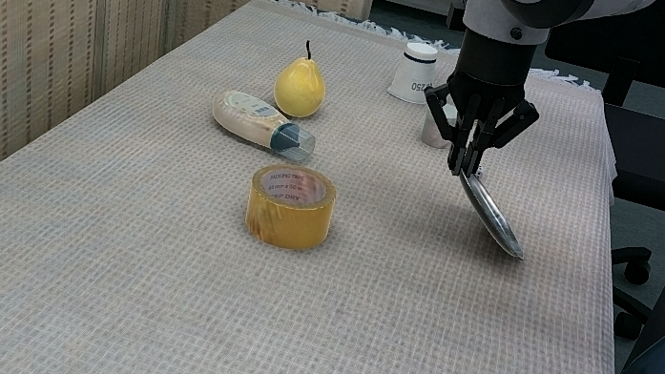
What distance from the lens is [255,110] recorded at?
1.08 metres

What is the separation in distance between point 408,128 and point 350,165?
0.579 ft

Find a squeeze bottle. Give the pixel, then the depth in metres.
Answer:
(231, 112), 1.077 metres

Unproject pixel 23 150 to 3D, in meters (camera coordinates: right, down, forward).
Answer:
(-0.380, -0.045, 0.956)

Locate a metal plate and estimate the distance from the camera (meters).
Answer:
[509,239], 0.991 meters

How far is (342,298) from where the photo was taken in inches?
32.82

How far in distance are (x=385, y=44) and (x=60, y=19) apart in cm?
61.9

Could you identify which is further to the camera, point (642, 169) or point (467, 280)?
point (642, 169)

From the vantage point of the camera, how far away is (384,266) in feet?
2.94

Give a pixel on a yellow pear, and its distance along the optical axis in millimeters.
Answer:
(302, 79), 1144 millimeters

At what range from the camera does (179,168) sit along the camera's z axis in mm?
992

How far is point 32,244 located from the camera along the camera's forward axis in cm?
80.5

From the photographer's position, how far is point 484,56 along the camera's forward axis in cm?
82.9

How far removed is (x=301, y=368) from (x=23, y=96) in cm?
67.1

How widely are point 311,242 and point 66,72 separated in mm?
605

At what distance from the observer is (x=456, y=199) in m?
1.06

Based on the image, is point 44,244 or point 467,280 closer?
point 44,244

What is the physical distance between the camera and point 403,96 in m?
1.31

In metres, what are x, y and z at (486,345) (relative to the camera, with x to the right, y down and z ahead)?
(0.153, 0.159, 0.814)

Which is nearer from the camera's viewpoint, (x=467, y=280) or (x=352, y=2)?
(x=467, y=280)
